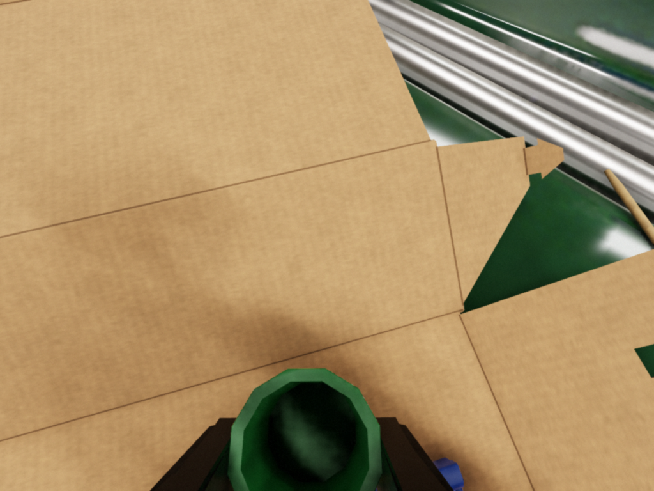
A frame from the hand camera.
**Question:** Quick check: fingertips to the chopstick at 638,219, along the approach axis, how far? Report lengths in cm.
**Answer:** approximately 10.0cm

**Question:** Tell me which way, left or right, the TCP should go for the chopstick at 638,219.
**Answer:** right

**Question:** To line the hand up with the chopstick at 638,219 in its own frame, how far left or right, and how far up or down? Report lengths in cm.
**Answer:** 20.4cm right; 6.9cm up

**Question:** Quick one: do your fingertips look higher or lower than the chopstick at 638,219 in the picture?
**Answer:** lower

